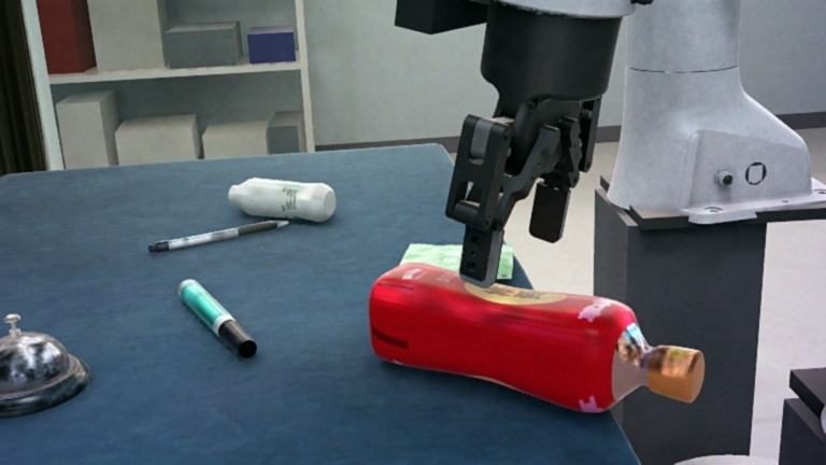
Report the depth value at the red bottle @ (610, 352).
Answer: 21.5 in.
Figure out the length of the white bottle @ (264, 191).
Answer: 4.5 in.
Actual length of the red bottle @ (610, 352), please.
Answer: 7.4 in.
